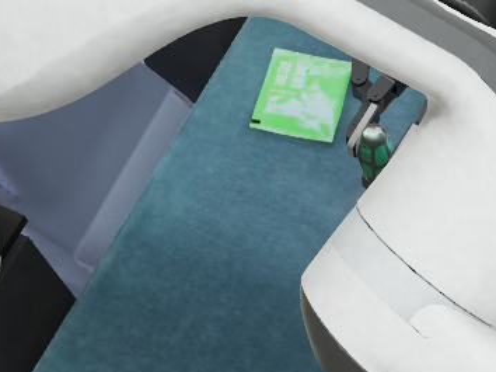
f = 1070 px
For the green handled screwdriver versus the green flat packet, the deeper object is the green flat packet.
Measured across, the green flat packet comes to 3.5 inches.
